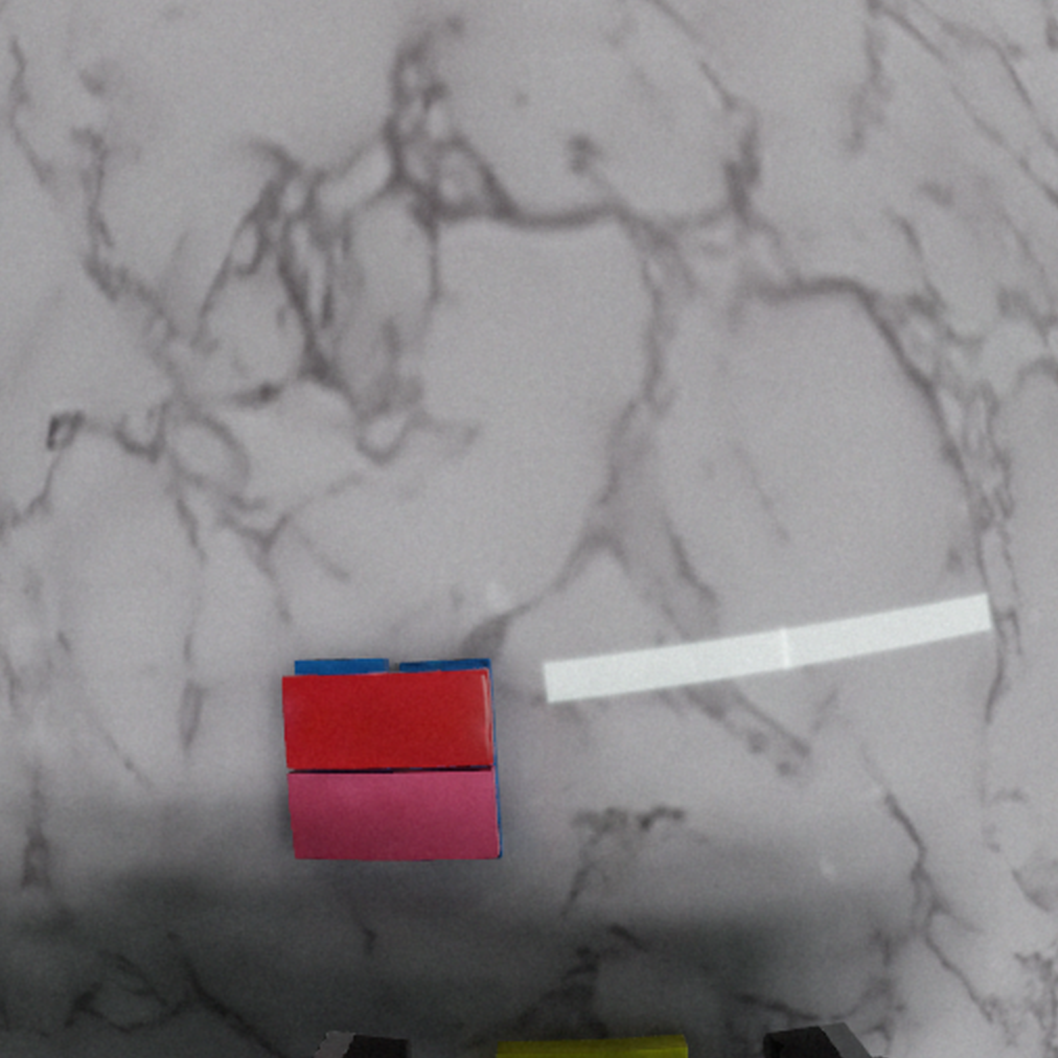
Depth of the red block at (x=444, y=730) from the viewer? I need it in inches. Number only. 6.1
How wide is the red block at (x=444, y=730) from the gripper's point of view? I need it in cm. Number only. 1.9
